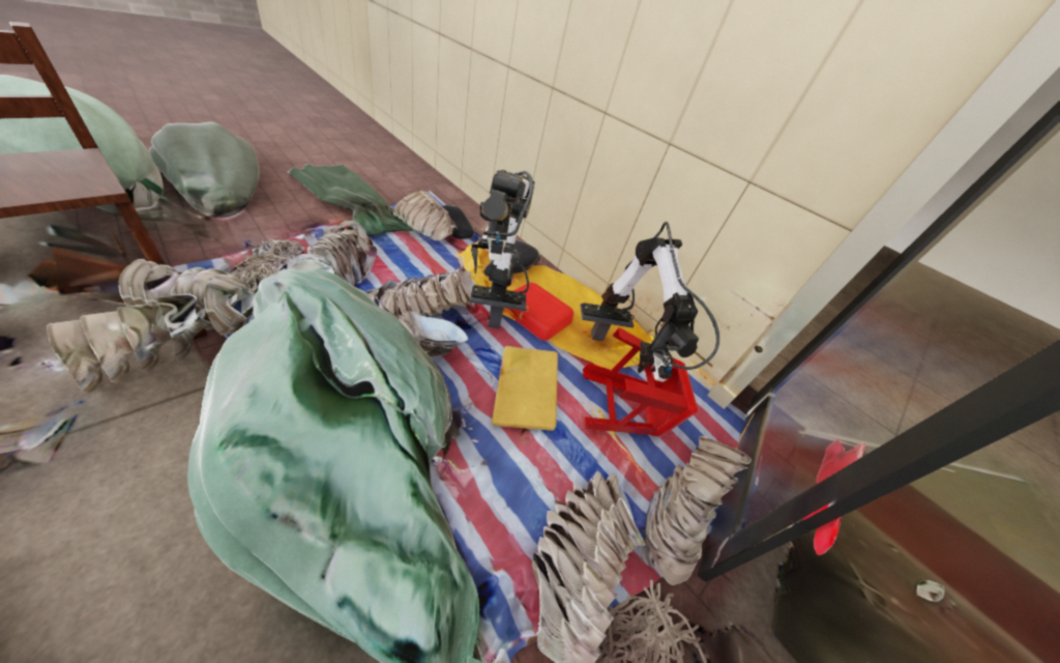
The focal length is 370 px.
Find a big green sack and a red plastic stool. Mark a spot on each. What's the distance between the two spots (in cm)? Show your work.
Big green sack: pixel (355, 332), depth ≈ 94.3 cm
Red plastic stool: pixel (677, 408), depth ≈ 119.6 cm
Gap across the image ≈ 95.4 cm
Depth gap = 119.6 − 94.3 = 25.3 cm
Total distance = √(gap across the image² + depth gap²) = √(95.4² + 25.3²) = 98.7 cm
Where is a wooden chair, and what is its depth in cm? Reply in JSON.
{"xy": [93, 184], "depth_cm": 119.7}
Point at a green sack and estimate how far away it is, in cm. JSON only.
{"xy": [228, 202], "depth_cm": 170.3}
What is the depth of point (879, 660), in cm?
98.0
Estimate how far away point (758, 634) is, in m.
0.96
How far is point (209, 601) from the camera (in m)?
0.80
